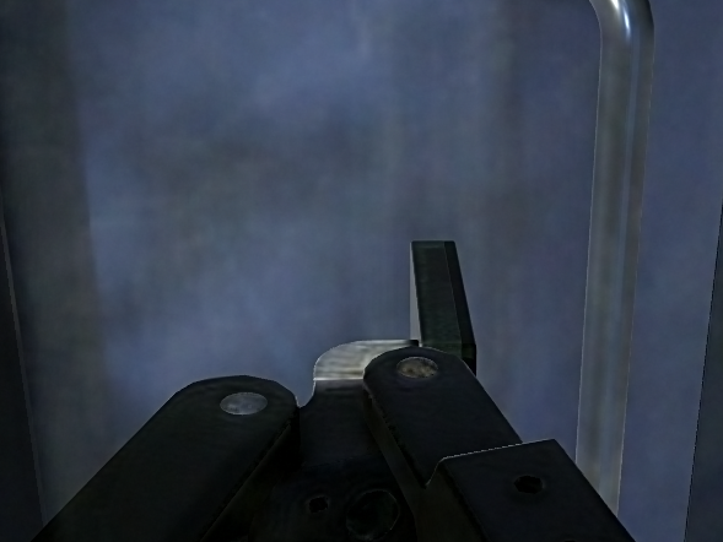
Need the farther of the point at (252,50) and the point at (670,7) from the camera.

the point at (670,7)

I'm wondering how far the point at (252,50) is from the point at (670,7).

9.0 cm

The point at (266,524) and the point at (587,454): which one is nearer to the camera?

the point at (266,524)

What distance separates the point at (591,155) from the camera?

21.1 cm

camera to the point at (471,193) distance pls

19.7 cm

What's the distance to the point at (182,180) from the camera position?

16.3 cm

